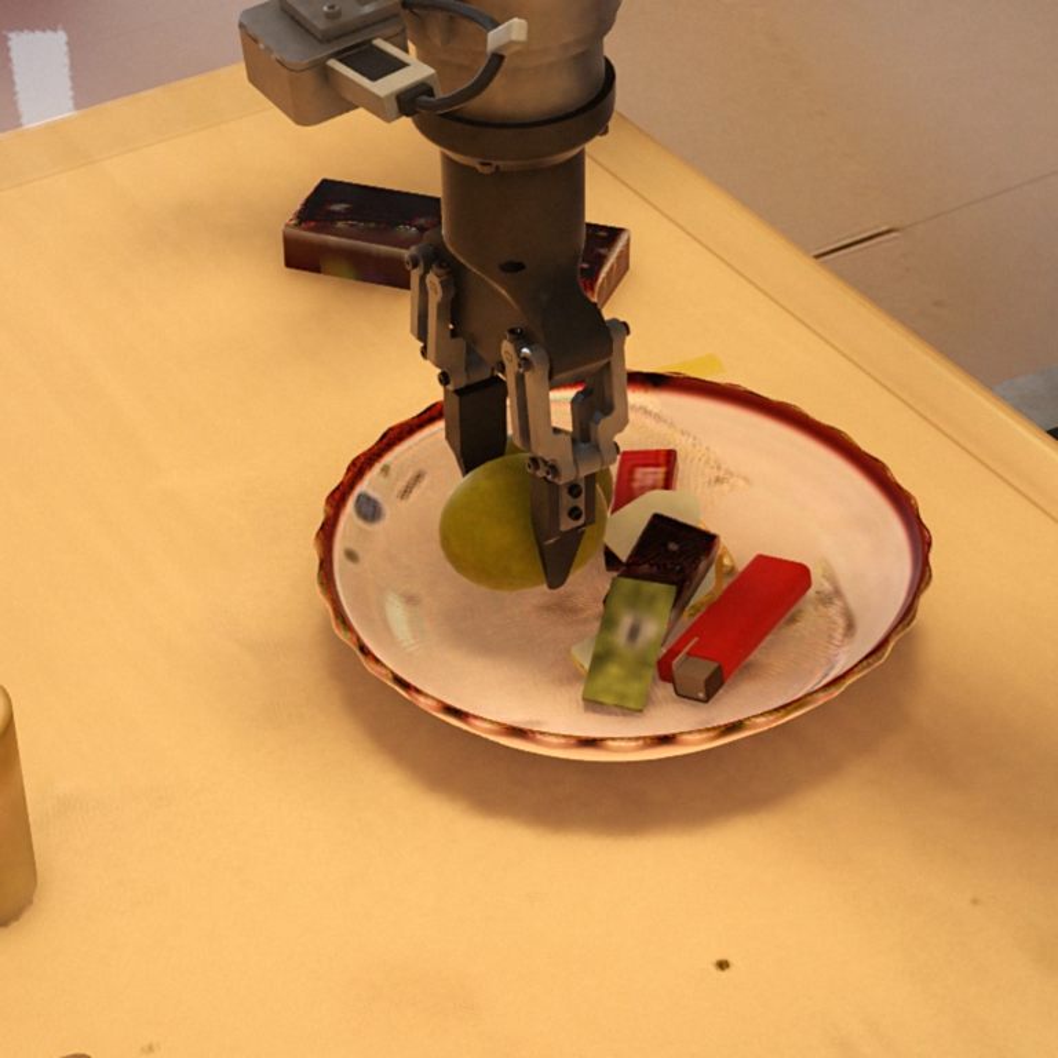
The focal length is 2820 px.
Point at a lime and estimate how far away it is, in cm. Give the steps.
Position in the image: (474, 524)
Endpoints: (480, 467), (496, 592)
Apparent size = sqrt((496 - 480)**2 + (592 - 467)**2) = 126 px
Actual size ~ 4.6 cm
Distance = focal length * actual size / apparent size = 2820 * 4.6 / 126 = 103.0 cm
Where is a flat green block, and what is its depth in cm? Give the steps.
Position in the image: (620, 675)
Endpoints: (596, 635), (659, 651)
Apparent size = sqrt((659 - 596)**2 + (651 - 635)**2) = 65 px
Actual size ~ 2.4 cm
Distance = focal length * actual size / apparent size = 2820 * 2.4 / 65 = 104.1 cm
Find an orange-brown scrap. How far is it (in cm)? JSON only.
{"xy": [715, 587], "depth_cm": 106.2}
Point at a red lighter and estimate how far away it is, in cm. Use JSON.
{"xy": [692, 657], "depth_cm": 104.1}
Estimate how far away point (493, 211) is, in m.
0.937
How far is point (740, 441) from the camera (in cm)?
114.4
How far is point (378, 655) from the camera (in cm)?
103.4
